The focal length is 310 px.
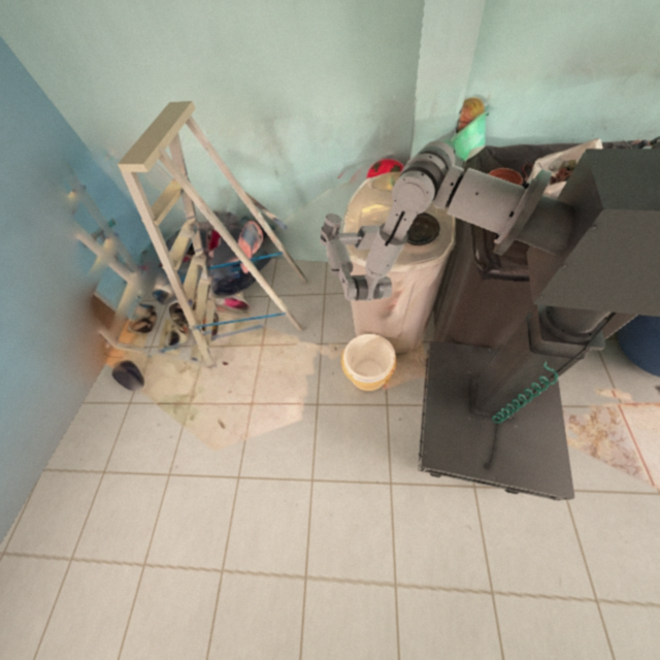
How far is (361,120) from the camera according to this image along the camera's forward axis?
1.574m

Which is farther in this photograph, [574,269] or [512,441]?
[512,441]

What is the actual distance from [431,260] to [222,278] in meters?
1.699

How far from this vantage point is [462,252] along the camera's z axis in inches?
53.76

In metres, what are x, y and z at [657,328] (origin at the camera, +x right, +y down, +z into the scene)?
(1.550, -0.007, 1.486)

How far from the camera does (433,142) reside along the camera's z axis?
26.78 inches

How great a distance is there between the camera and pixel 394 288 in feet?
4.749

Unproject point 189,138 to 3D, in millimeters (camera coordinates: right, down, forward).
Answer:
(-823, -1119, 1836)

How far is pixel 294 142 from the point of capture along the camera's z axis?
1.740 meters

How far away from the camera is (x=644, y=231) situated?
0.505 m

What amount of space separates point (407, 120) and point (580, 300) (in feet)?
4.282

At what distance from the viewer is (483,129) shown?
4.656 feet

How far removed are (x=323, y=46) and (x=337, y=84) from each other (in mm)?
147

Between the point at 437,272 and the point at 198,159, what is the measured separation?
161.6 centimetres

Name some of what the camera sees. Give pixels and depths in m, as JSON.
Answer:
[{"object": "dark shoe", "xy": [133, 381], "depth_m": 2.125}, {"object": "white yellow bucket", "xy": [359, 354], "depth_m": 1.976}, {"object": "step ladder", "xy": [167, 118], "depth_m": 1.284}]

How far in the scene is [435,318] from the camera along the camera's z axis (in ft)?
6.674

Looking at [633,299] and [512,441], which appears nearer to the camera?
[633,299]
